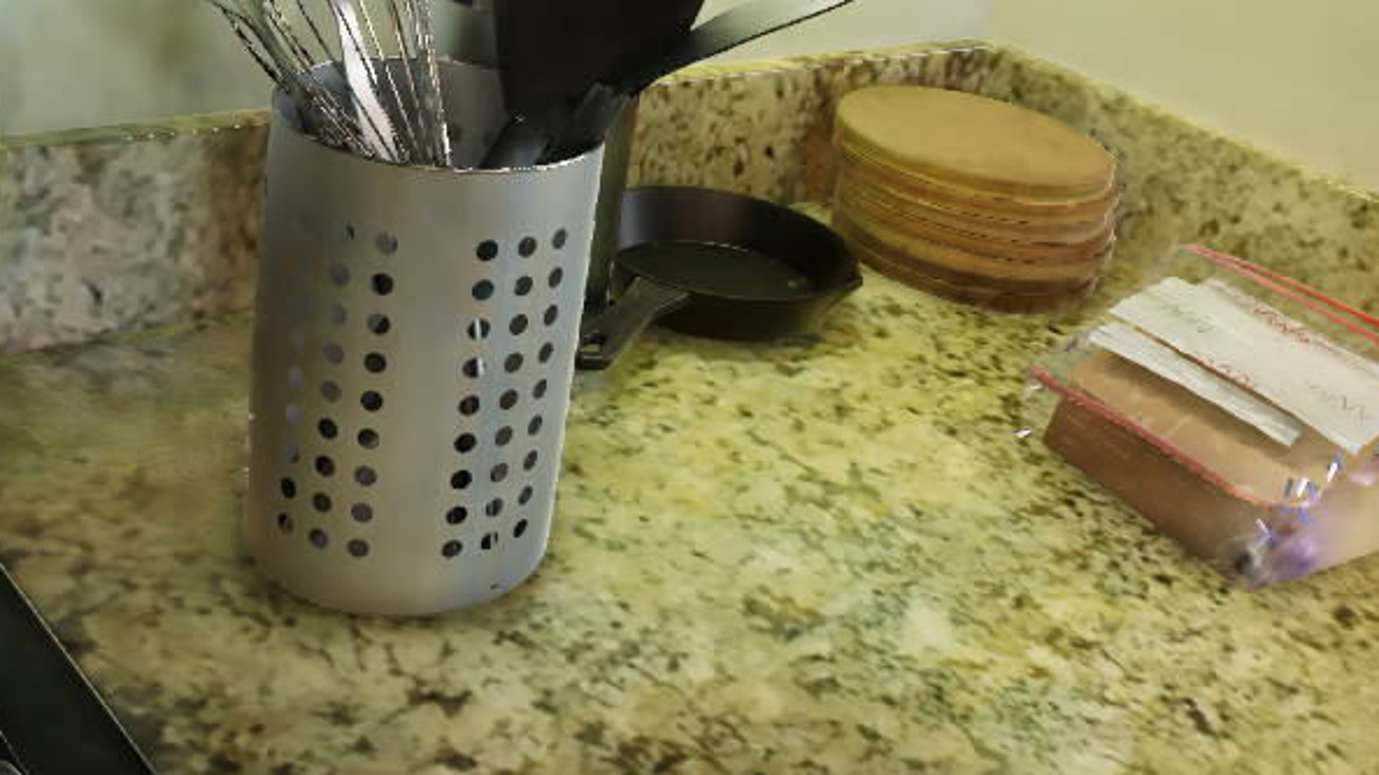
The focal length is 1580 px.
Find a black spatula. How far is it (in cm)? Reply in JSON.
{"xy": [582, 19], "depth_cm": 58.6}
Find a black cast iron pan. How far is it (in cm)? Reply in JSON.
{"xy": [749, 243], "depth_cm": 95.9}
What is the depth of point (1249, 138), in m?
1.027
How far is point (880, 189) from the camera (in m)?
0.956
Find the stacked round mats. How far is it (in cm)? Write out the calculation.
Position in the image: (1010, 133)
Endpoints: (835, 113), (1113, 175)
Size in the image = √((1113 − 835)² + (175 − 113)²) = 285 px
Actual size ≈ 17.5 cm
Depth = focal length × actual size ÷ size in the image = 1580 × 17.5 ÷ 285 = 97.0 cm
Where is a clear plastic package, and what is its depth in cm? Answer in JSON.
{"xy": [1201, 406], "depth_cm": 72.7}
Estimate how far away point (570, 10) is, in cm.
58.5
